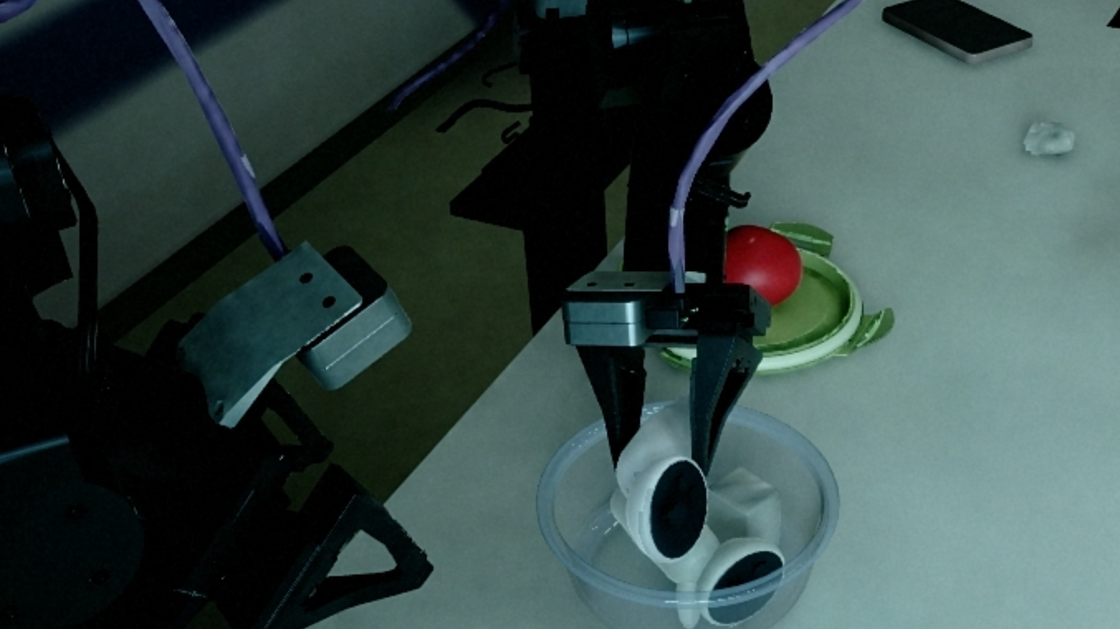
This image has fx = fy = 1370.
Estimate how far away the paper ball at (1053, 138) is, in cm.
120.2
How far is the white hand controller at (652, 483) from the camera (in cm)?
74.3
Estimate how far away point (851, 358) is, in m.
0.968
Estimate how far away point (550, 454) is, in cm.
89.7
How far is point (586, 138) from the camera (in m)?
1.165
